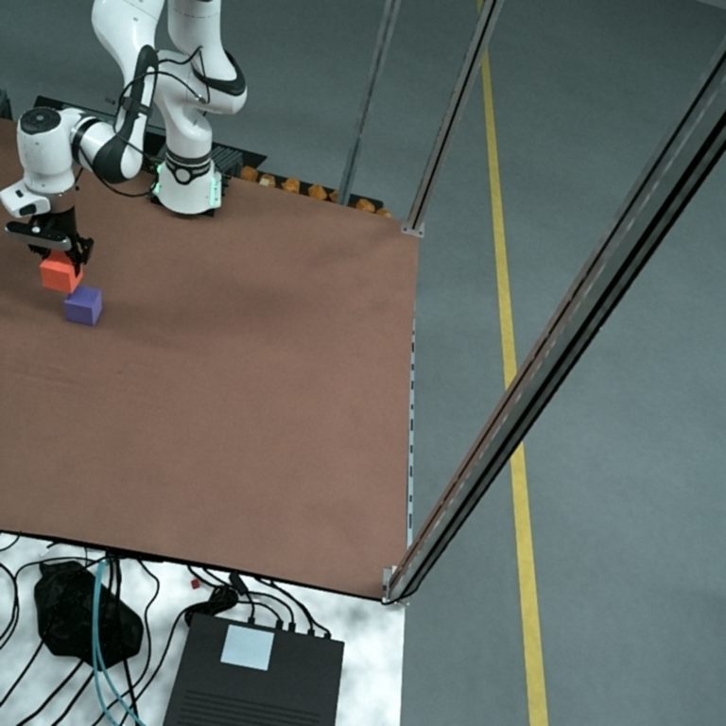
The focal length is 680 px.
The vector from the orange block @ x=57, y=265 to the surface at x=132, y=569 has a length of 0.66 m.
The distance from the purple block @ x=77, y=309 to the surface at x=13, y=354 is 0.16 m.
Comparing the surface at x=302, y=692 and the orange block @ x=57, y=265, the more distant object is the orange block @ x=57, y=265.
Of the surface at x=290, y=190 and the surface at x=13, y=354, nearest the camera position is the surface at x=13, y=354.
